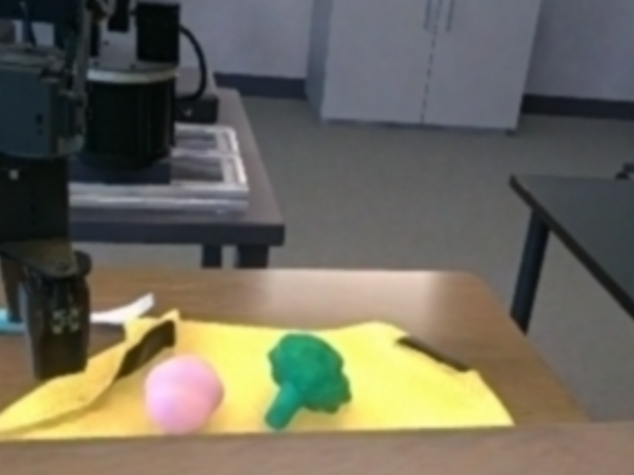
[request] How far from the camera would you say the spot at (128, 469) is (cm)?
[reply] 24.9 centimetres
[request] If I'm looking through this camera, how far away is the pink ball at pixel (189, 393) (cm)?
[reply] 45.9 centimetres
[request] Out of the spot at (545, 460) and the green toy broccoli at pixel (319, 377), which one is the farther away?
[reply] the green toy broccoli at pixel (319, 377)
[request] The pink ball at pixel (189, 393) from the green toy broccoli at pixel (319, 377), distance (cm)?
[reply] 7.0 centimetres
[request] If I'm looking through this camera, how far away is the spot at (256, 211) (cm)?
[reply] 77.5 centimetres
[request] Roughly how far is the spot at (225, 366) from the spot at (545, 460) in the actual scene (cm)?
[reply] 30.3 centimetres
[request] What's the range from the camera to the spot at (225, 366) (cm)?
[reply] 54.4 centimetres
